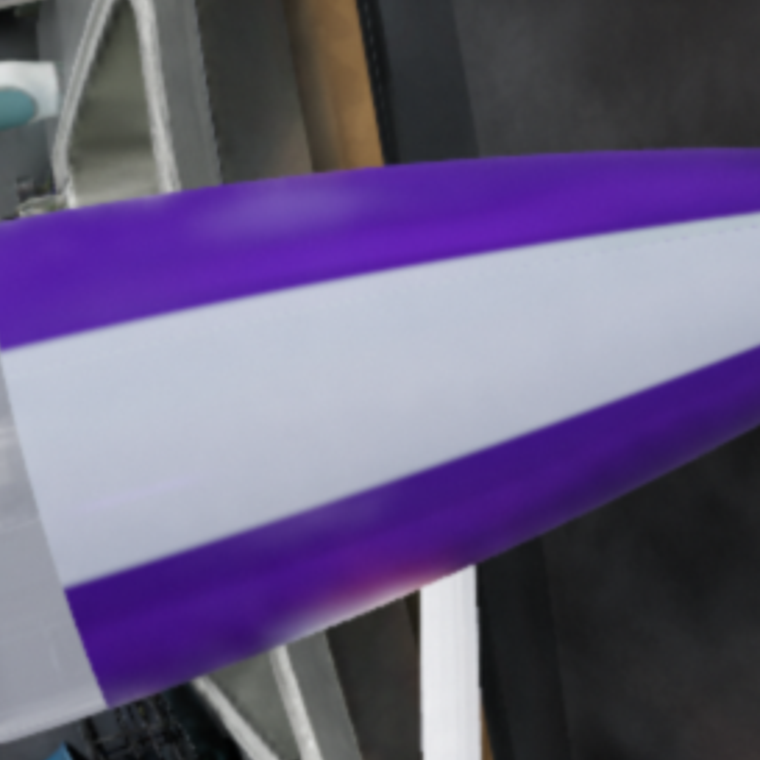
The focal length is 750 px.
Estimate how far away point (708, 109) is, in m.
0.140
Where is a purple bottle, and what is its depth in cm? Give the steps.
Position in the image: (552, 310)
Edge pixels: (257, 181), (391, 601)
Span in the image = sqrt((391 - 257)^2 + (601 - 181)^2) = 441 px
True span ≈ 4.0 cm
Depth = focal length * true span / span in the image = 750 * 4.0 / 441 = 6.8 cm
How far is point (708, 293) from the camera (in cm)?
8.2
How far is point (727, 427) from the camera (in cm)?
9.4
